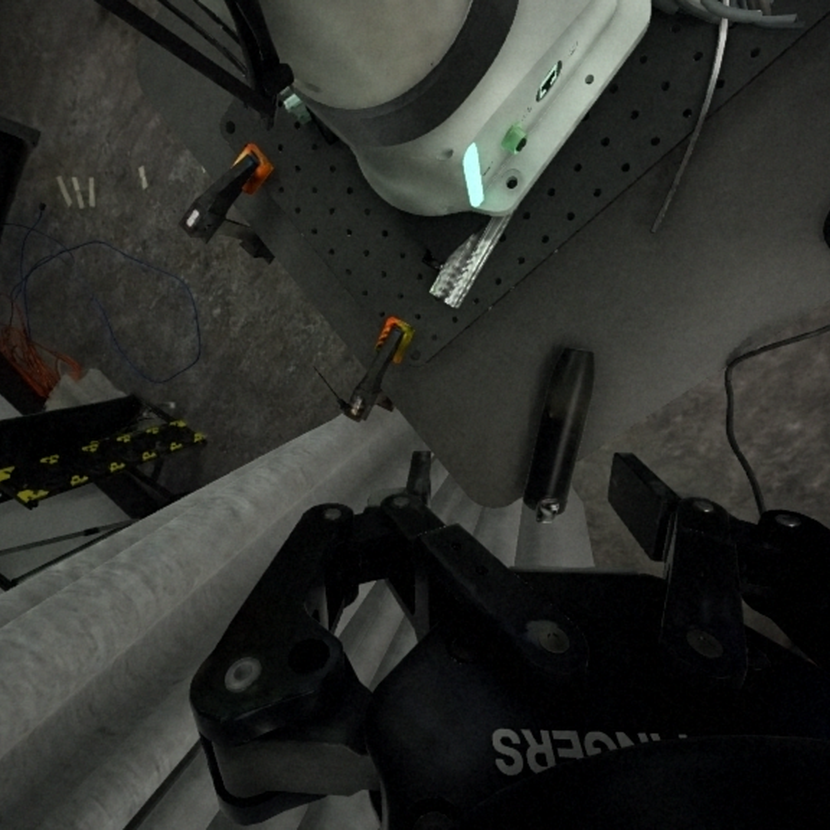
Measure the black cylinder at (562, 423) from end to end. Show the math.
Real size ≈ 15.3 cm
Opposite edges: (539, 522), (580, 349)
Size in the image = sqrt((580 - 539)^2 + (522 - 349)^2) = 178 px
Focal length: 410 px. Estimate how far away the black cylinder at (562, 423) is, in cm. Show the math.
Distance = focal length * real size / size in the image = 410 * 15.3 / 178 = 35.2 cm
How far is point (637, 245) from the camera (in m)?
0.34
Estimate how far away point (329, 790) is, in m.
0.07
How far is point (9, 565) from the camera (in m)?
1.31
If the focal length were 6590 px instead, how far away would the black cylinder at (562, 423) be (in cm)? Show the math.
Distance = focal length * real size / size in the image = 6590 * 15.3 / 178 = 566.4 cm
